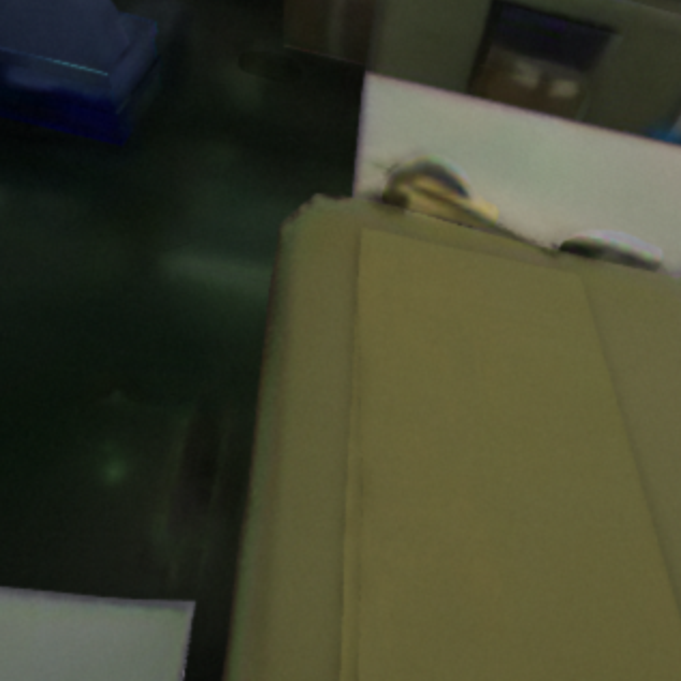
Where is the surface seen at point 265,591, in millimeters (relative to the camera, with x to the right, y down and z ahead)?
(-36, 118, 203)

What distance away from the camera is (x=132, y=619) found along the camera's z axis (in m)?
0.277

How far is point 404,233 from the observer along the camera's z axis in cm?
43.3

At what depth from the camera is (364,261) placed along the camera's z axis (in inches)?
15.40

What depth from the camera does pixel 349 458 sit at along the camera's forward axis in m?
0.262

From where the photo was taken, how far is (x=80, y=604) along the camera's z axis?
0.939 feet

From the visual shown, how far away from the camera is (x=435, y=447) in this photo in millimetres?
273

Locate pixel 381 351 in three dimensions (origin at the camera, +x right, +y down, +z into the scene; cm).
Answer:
(2.7, 1.4, 32.5)

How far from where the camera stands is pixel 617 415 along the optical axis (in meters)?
0.314

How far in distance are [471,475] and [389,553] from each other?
7.1cm

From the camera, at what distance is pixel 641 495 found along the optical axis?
10.61 inches

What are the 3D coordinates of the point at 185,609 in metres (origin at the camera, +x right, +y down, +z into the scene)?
(-0.103, 0.177, 0.283)

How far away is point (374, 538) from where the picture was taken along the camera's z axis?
0.742 ft

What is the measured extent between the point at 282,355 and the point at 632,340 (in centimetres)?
27.0
